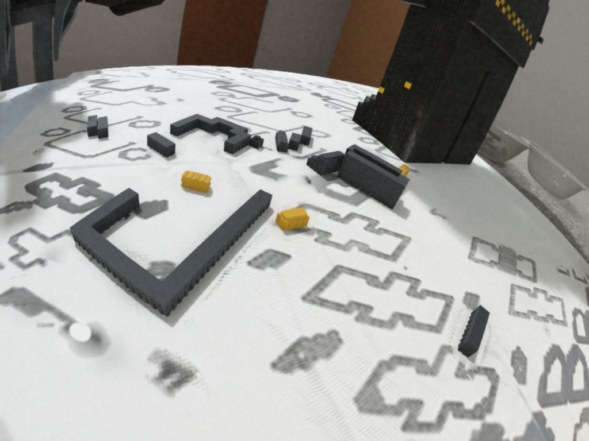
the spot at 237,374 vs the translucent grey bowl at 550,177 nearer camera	spot at 237,374
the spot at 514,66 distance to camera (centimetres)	22.0
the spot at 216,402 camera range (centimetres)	7.2
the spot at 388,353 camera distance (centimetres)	9.9
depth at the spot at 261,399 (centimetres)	7.7
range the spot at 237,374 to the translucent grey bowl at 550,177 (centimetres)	60.8
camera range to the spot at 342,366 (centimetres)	9.2
